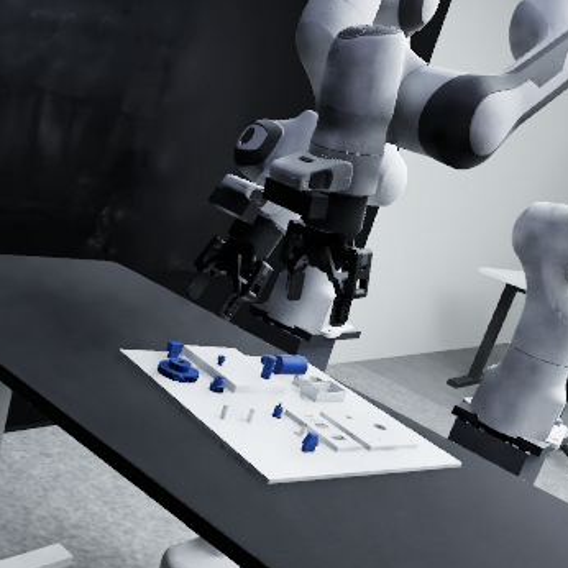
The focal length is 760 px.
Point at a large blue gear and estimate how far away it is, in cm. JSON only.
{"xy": [164, 366], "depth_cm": 111.7}
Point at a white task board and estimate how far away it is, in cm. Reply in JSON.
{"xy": [271, 450], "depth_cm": 97.3}
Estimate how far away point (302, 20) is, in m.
1.230
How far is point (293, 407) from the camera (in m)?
1.144
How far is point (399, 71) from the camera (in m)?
0.845
